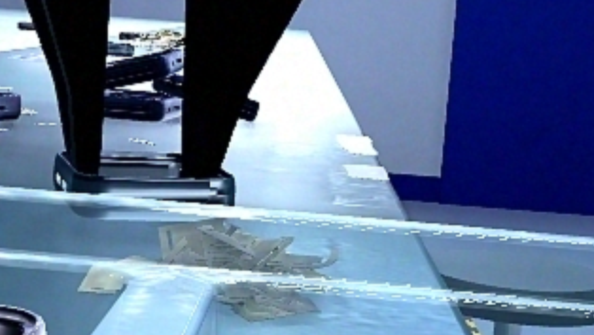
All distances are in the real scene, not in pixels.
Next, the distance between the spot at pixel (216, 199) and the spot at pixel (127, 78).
It's about 29.6 cm.
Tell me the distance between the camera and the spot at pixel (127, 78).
I'd say 59.1 cm.
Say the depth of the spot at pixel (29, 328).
I'd say 17.3 cm.
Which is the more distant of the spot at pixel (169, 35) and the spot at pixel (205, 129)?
the spot at pixel (169, 35)
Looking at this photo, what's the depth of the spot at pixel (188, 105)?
About 33.7 cm from the camera.
